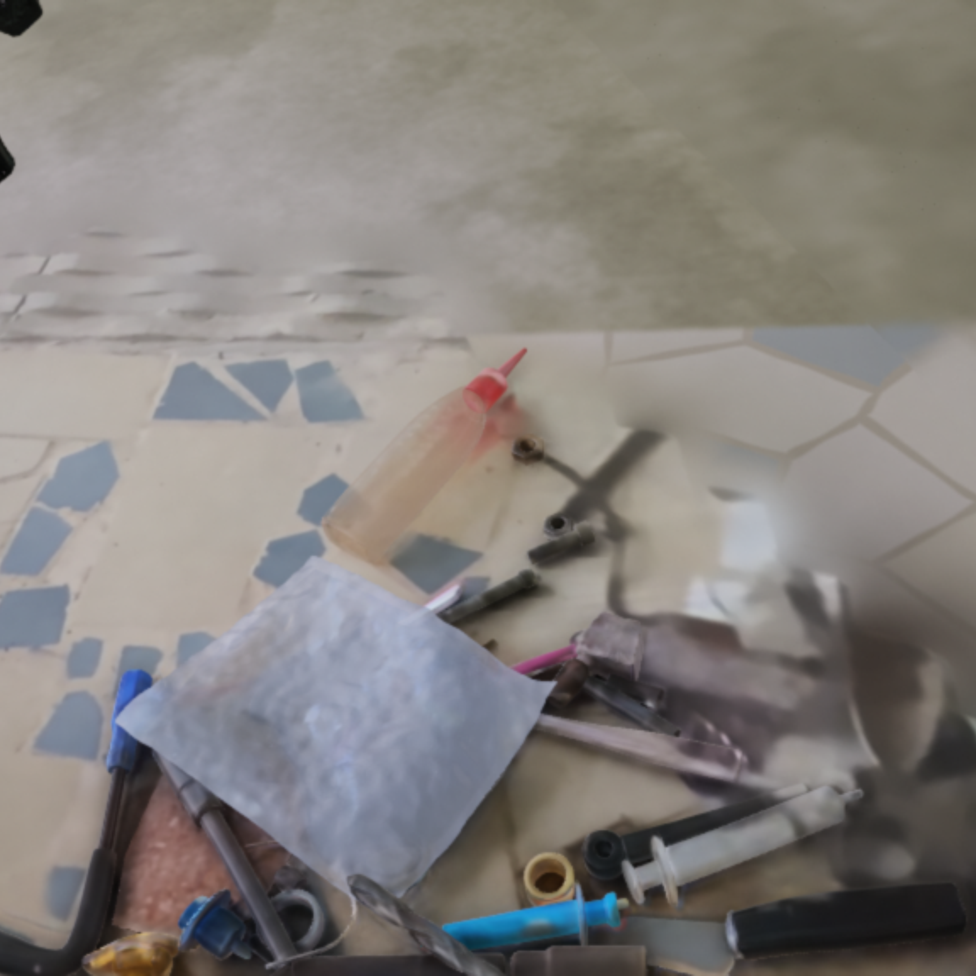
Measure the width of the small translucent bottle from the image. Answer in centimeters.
3.6 cm
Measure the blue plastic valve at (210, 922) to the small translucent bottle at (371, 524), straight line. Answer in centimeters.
21.6 cm
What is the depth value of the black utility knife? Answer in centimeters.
52.4 cm
